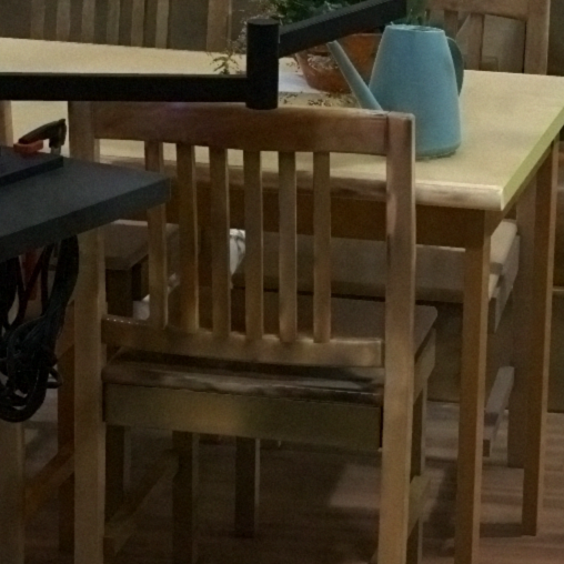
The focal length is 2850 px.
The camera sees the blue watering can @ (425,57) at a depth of 3.90 m.
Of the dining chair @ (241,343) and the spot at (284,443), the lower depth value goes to the dining chair @ (241,343).
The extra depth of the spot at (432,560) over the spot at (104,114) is 0.68 m.
